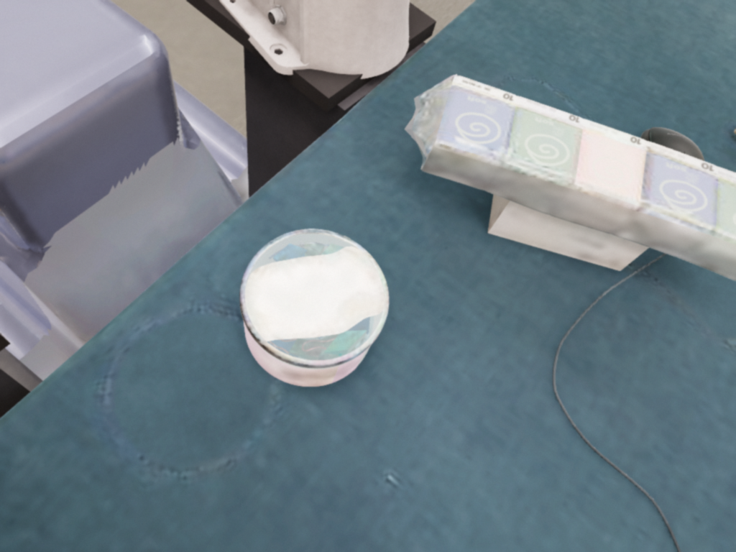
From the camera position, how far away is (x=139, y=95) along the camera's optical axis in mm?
525

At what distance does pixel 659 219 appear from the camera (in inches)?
16.75

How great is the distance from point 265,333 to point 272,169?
15.86 inches

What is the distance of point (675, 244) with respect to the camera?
0.45 metres

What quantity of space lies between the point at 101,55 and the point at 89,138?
0.07m

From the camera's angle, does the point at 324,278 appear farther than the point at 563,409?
No

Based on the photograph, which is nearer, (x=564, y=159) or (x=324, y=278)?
(x=324, y=278)

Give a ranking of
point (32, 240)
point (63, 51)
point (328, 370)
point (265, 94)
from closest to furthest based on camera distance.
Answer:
point (328, 370) → point (63, 51) → point (32, 240) → point (265, 94)

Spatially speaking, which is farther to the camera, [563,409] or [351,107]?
[351,107]

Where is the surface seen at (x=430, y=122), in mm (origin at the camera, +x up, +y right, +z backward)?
(117, 48, -434)

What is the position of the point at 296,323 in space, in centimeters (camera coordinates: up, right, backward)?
(-3.2, -4.8, -37.9)

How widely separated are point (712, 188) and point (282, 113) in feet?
1.39

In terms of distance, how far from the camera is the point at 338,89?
537 millimetres

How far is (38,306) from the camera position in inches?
26.21

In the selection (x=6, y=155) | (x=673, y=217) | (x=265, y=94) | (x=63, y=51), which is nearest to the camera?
(x=673, y=217)

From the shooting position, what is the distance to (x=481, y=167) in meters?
0.43

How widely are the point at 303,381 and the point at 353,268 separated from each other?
0.289 feet

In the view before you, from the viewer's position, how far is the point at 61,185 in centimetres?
51.7

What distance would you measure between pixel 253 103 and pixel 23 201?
0.27 metres

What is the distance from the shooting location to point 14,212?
0.50m

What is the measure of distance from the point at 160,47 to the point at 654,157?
1.446 feet

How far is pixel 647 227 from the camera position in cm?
43.7

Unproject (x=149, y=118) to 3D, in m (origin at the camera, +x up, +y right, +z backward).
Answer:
(0.155, -0.214, -0.557)
